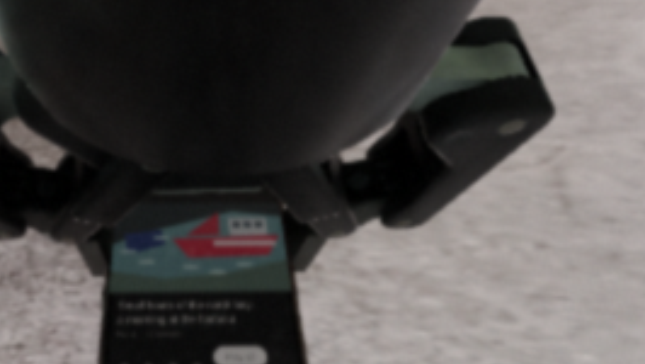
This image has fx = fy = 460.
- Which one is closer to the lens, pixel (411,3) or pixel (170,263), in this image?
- pixel (411,3)
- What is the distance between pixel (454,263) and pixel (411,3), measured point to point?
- 0.28 meters
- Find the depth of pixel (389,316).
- 0.28 meters
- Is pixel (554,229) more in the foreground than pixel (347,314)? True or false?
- false
